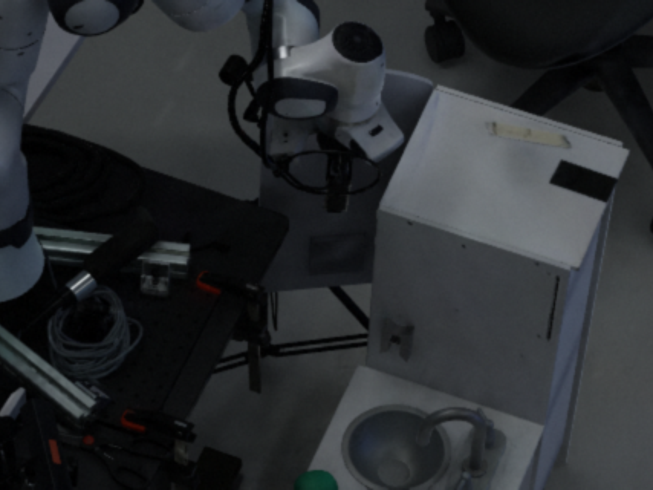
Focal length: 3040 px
the grey tap spout seen at <480, 432> camera range = 4.44 metres
depth reading for the gray coiled cable seen at <74, 371> = 4.29 metres
measured depth of the point at <211, 359> = 4.34 metres
